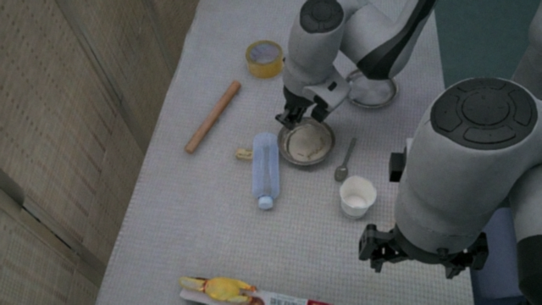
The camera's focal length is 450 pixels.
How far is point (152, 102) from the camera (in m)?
1.604
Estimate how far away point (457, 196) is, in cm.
35.5
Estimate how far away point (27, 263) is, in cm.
82.1
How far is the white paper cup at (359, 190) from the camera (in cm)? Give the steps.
Actual span ≈ 9.1 cm
Opposite edges: (343, 211), (369, 179)
Apparent span = √((369 − 343)² + (211 − 179)²) = 41 px
Depth = focal length × actual span / apparent span = 450 × 9.1 / 41 = 99.9 cm
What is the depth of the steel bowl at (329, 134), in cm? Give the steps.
Actual span ≈ 13.5 cm
Opposite edges: (281, 154), (331, 129)
Apparent span = √((331 − 281)² + (154 − 129)²) = 56 px
Depth = focal length × actual span / apparent span = 450 × 13.5 / 56 = 108.5 cm
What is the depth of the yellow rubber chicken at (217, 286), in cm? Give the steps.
Actual span ≈ 4.2 cm
Opposite edges: (216, 300), (218, 277)
Apparent span = √((218 − 216)² + (300 − 277)²) = 23 px
Depth = focal length × actual span / apparent span = 450 × 4.2 / 23 = 82.2 cm
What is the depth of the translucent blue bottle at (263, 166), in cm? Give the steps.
Actual span ≈ 5.9 cm
Opposite edges: (252, 166), (278, 166)
Apparent span = 278 − 252 = 26 px
Depth = focal length × actual span / apparent span = 450 × 5.9 / 26 = 102.1 cm
